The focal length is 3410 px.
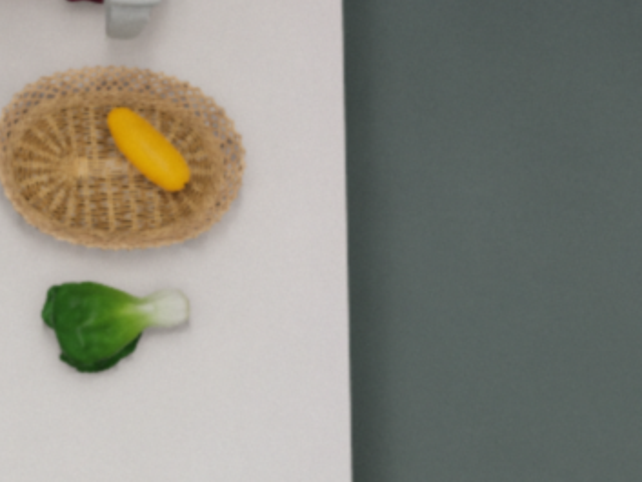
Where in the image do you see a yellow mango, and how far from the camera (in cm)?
(142, 135), 412.5 cm

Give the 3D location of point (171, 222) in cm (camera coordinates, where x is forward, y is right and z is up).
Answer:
(415.3, -18.2, 2.2)

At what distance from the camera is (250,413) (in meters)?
4.119

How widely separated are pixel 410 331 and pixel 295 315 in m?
0.863

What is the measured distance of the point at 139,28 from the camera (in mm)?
4081

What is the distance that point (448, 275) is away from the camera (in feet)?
16.598

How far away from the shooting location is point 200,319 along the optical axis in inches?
162.88

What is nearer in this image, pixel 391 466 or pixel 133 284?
pixel 133 284

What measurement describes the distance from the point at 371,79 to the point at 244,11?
2.845 feet

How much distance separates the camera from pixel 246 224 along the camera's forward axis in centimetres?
418.8

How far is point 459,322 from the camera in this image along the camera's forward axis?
5042 millimetres

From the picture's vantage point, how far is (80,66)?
4191 millimetres

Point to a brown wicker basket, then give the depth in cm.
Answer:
(48, 153), 413.6 cm

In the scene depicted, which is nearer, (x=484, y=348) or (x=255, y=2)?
(x=255, y=2)

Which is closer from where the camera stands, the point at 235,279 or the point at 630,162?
the point at 235,279

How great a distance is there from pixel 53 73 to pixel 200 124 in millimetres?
190

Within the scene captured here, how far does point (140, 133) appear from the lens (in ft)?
13.537

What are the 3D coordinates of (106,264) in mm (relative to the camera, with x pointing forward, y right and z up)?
(4126, -259, -29)

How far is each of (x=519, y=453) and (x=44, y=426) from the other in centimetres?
114.6

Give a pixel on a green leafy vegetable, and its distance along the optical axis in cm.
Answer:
(113, 319), 405.0 cm
